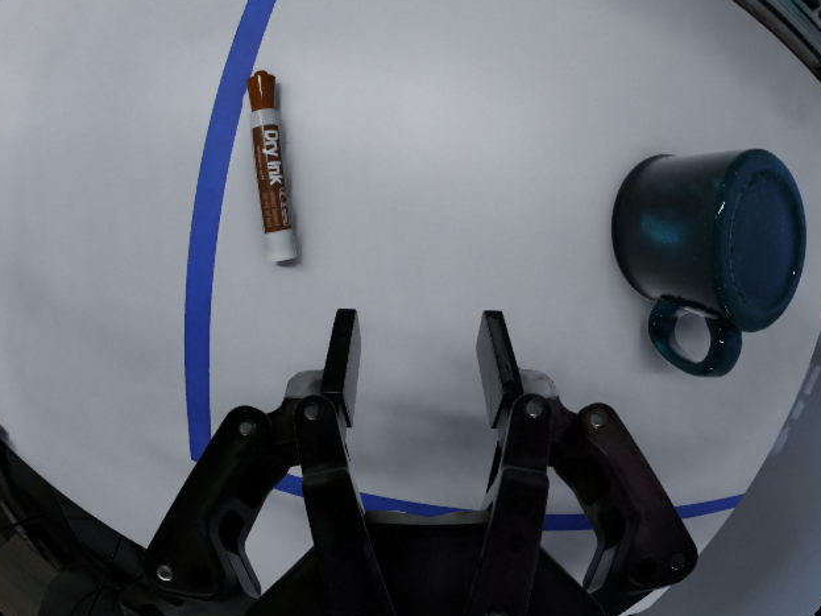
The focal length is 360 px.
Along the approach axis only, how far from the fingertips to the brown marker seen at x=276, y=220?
7.9 cm.
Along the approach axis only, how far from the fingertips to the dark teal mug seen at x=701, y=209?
2.1 cm.
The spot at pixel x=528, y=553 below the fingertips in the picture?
Yes.
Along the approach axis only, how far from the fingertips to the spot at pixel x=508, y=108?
12.2 cm.
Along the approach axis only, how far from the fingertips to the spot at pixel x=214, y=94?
13.7 cm.
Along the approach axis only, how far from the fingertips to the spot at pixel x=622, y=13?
16.1 cm.
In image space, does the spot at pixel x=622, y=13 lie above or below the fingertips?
Above.
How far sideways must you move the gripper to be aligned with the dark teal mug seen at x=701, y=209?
Right: 12.9 cm.
